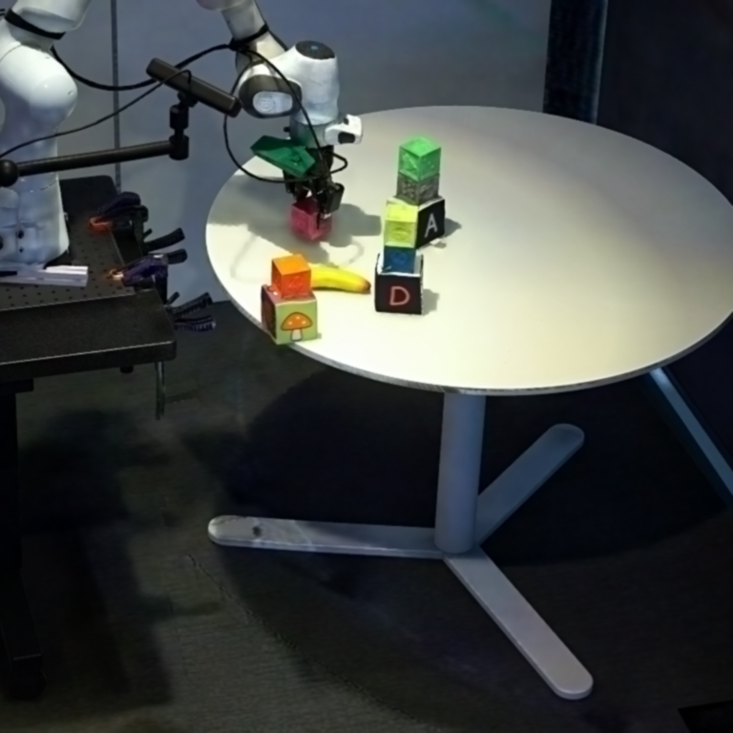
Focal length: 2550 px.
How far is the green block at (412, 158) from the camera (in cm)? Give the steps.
Actual span ~ 7.4 cm
Endpoints: (398, 158), (439, 160)
Span in pixels = sqrt((439 - 398)**2 + (160 - 158)**2) = 41 px
Depth = focal length * actual span / span in pixels = 2550 * 7.4 / 41 = 460.2 cm
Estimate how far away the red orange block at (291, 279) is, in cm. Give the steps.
Actual span ~ 7.1 cm
Endpoints: (289, 255), (293, 296)
Span in pixels = sqrt((293 - 289)**2 + (296 - 255)**2) = 41 px
Depth = focal length * actual span / span in pixels = 2550 * 7.1 / 41 = 441.6 cm
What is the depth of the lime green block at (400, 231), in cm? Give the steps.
Actual span ~ 7.4 cm
Endpoints: (399, 247), (402, 205)
Span in pixels = sqrt((402 - 399)**2 + (247 - 205)**2) = 42 px
Depth = focal length * actual span / span in pixels = 2550 * 7.4 / 42 = 449.3 cm
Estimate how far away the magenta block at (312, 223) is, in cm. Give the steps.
Actual span ~ 7.1 cm
Endpoints: (301, 201), (319, 236)
Span in pixels = sqrt((319 - 301)**2 + (236 - 201)**2) = 39 px
Depth = focal length * actual span / span in pixels = 2550 * 7.1 / 39 = 464.2 cm
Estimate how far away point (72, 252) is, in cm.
453.3
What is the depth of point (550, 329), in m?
4.411
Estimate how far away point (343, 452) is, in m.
5.368
